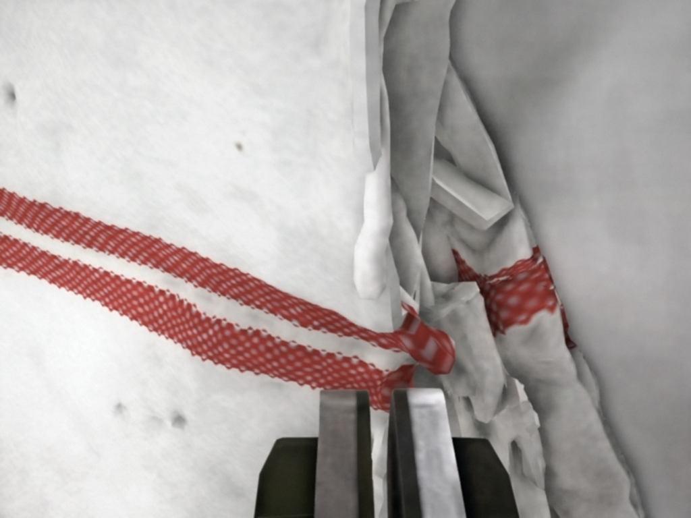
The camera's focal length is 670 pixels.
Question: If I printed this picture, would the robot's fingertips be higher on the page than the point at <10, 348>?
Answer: No.

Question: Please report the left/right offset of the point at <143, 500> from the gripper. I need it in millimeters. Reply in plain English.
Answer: Something like 50 mm left.

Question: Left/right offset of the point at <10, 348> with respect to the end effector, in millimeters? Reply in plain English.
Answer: Estimate: 83 mm left.

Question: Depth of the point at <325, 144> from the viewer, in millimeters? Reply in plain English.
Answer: About 77 mm from the camera.

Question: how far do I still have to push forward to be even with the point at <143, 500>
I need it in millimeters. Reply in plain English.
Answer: Around 29 mm forward.

